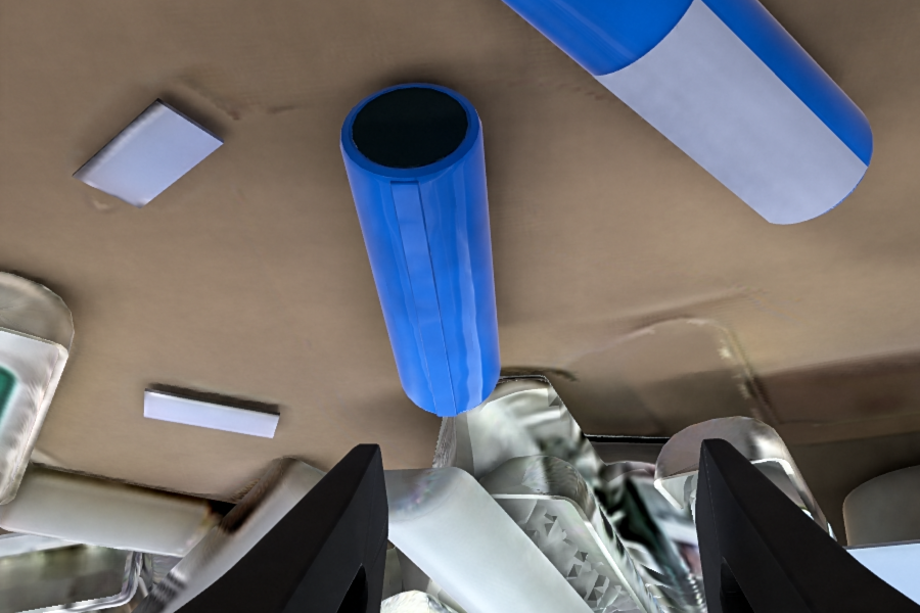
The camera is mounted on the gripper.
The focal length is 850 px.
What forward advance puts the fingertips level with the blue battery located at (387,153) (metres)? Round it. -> 0.03 metres ahead.
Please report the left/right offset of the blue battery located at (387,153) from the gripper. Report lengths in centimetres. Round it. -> Just about 2 centimetres to the left.
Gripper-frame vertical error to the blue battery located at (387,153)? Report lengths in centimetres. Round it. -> Move 3 centimetres up.
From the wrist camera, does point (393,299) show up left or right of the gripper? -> Pretty sure it's left.
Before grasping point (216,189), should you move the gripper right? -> No
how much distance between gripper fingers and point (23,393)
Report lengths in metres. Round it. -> Approximately 0.16 metres.
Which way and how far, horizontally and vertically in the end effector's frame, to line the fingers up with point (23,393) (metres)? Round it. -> The gripper should go 0.13 metres to the left and 0.06 metres down.
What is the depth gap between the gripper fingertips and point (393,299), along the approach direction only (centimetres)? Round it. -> About 4 centimetres, forward only.
